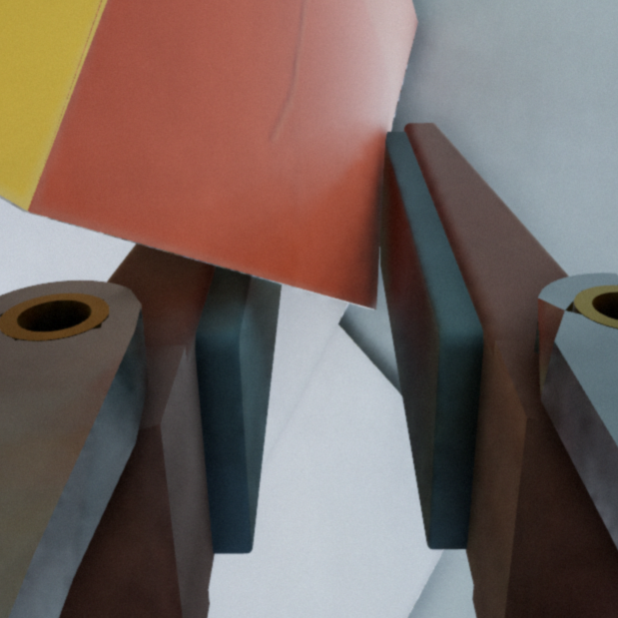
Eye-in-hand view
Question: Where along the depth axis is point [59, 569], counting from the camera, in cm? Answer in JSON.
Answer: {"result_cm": 3.1}

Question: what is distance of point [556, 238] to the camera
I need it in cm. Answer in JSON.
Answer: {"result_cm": 12.9}

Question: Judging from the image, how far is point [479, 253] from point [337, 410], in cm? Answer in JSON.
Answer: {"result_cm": 7.5}

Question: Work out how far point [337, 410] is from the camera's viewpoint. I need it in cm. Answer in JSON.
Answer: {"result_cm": 13.8}

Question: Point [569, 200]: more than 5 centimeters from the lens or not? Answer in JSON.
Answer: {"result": true}

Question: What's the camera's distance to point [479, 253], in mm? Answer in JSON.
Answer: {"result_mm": 66}

